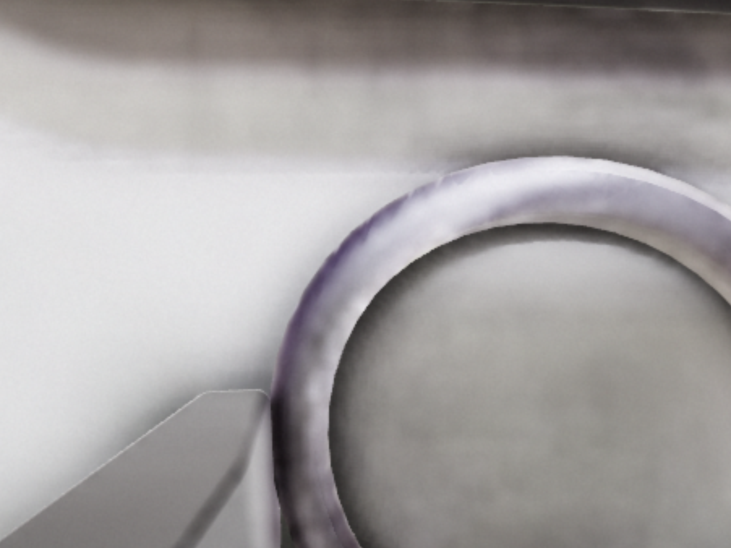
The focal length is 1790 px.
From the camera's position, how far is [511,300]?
0.379 ft

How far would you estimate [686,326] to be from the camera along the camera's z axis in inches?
4.54

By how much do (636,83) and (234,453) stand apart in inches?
1.46

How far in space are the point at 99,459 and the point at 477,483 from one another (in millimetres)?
24

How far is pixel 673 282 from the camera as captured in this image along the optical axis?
11.5 cm

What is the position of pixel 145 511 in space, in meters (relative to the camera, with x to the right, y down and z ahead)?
(-0.011, 0.011, 0.089)

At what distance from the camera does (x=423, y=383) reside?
0.116m

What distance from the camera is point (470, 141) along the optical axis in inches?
4.53

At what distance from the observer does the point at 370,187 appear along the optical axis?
0.379 ft

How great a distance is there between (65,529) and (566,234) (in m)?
0.042

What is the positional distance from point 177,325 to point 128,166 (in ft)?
0.035

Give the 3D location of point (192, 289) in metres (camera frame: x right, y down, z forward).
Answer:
(-0.011, 0.001, 0.116)

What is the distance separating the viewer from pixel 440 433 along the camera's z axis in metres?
0.116

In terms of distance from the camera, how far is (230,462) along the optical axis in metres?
0.095

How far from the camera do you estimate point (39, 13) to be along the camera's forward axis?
115 mm

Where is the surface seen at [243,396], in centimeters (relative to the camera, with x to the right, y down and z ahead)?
(-0.7, 0.7, 10.7)
